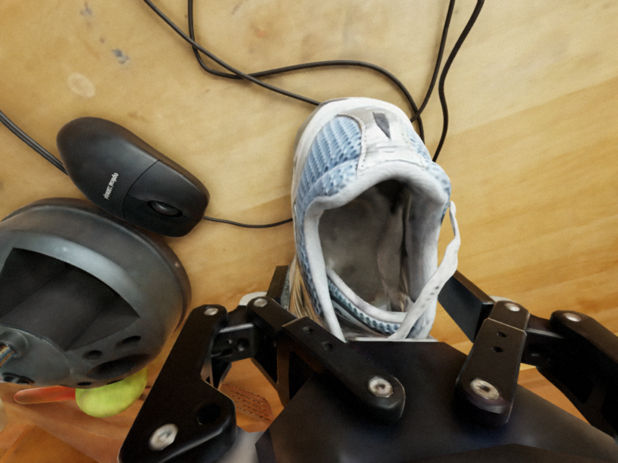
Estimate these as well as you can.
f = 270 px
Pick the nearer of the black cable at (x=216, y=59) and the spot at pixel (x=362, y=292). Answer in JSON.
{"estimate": "black cable at (x=216, y=59)"}
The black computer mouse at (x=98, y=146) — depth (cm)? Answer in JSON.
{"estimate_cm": 17.3}
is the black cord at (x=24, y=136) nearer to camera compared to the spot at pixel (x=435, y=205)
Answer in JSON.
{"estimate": false}
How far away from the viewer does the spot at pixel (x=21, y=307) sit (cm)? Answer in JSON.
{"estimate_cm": 18.5}
